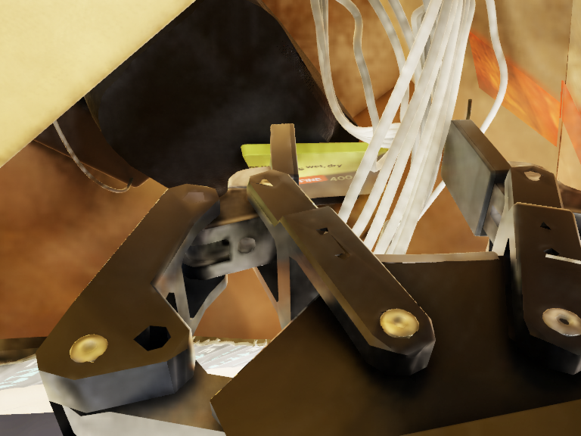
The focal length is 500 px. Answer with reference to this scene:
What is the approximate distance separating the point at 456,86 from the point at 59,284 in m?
0.224

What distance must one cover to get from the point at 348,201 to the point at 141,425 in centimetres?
8.2

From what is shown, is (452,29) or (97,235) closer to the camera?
(452,29)

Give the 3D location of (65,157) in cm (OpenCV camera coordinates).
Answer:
(-15.5, -4.2, 34.2)

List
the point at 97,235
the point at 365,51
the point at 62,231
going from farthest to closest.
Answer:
the point at 365,51
the point at 97,235
the point at 62,231

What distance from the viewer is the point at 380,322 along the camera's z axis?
0.251ft

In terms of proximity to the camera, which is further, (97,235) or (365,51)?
(365,51)

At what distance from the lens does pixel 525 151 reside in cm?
31.6

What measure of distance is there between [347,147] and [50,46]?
0.745 ft

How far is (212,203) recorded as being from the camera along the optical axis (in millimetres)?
115

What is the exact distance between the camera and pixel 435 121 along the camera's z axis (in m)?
0.157

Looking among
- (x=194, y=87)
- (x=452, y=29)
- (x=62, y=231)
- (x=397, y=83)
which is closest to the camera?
(x=397, y=83)

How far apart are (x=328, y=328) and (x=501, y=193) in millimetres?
70

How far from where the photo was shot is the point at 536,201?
0.114 m

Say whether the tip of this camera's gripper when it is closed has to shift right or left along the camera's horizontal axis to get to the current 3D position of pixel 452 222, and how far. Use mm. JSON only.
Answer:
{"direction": "right", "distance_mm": 118}

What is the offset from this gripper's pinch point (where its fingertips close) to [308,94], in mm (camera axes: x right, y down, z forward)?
(-17, -43, 104)

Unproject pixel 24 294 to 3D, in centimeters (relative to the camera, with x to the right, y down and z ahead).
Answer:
(-13.2, 3.8, 24.6)

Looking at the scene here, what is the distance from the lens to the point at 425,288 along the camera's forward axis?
94 millimetres

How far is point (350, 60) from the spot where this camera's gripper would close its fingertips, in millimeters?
304

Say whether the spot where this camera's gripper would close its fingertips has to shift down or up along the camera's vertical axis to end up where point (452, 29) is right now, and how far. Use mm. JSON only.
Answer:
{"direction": "up", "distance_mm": 37}

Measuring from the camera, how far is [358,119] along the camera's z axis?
1.691ft

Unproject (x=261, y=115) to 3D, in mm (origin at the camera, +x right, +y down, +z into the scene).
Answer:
(-16, -57, 275)

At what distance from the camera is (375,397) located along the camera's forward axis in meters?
0.073

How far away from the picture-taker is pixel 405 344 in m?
0.073

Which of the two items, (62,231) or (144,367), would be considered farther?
(62,231)
